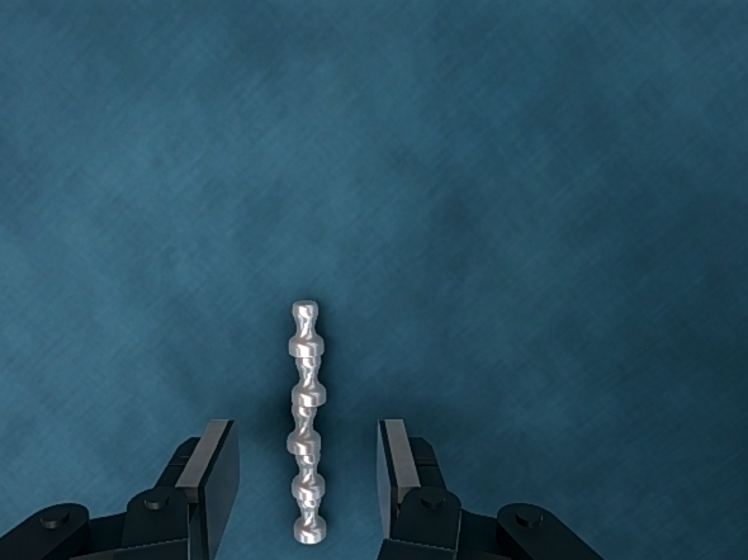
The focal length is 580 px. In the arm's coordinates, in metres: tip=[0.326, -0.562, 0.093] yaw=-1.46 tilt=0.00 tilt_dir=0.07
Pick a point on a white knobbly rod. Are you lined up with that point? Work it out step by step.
White knobbly rod: at (307, 494)
Where the gripper would land: (310, 427)
Error right in the image ≈ -0.001 m
Error up in the image ≈ -0.021 m
Image right, in the arm's axes = (cos(yaw), sin(yaw)) = (cos(-1.46), sin(-1.46)) = (0.111, -0.994)
Image up, in the arm's axes = (-sin(yaw), cos(yaw)) = (0.994, 0.111)
Move = error right × image right + error up × image up = -0.001 × (0.111, -0.994) + (-0.021) × (0.994, 0.111) = (-0.021, -0.001) m
Target = tip + move = (0.326, -0.562) + (-0.021, -0.001) = (0.305, -0.563) m
Distance to move = √((-0.021)² + (-0.001)²) = 0.021 m
Lined up (within 0.02 m)? 0.021 ≥ 0.02, so no
